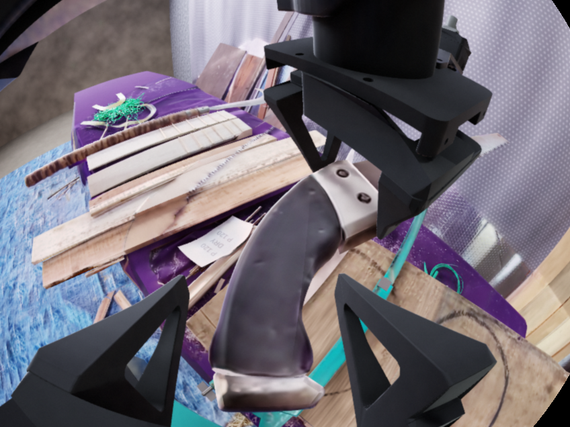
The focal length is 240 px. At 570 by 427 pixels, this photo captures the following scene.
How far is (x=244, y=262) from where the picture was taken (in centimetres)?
11.6

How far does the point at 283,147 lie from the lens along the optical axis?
51.6 centimetres

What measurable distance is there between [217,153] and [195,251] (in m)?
0.230

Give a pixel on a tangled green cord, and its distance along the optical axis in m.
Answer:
(129, 103), 0.595 m

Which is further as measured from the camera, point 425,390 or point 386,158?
point 386,158

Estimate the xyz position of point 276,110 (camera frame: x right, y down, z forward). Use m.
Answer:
(-0.004, -0.060, 0.133)

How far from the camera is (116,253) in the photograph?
0.974 feet

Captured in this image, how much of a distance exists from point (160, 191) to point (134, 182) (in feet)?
0.222

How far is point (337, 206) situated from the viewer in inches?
5.86

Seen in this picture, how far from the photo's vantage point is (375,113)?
2.87 inches

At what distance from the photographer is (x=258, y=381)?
0.078 meters

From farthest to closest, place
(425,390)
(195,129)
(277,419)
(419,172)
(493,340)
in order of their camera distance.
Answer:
(195,129) > (493,340) > (277,419) > (419,172) > (425,390)

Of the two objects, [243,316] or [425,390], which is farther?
[243,316]

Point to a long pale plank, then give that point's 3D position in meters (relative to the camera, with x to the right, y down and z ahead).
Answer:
[198, 180], at (-0.154, -0.058, 0.411)

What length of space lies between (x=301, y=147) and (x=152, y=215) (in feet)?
1.009

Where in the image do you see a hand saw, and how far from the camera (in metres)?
[281, 255], 0.120 metres

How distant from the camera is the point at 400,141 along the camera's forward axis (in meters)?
0.071

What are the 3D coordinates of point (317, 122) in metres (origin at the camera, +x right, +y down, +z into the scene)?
(0.015, -0.040, 0.101)

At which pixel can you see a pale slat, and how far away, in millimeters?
(137, 145), 457 millimeters

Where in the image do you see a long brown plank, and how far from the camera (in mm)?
(64, 264), 259 mm

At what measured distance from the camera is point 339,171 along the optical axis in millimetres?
173

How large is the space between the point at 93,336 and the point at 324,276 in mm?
258
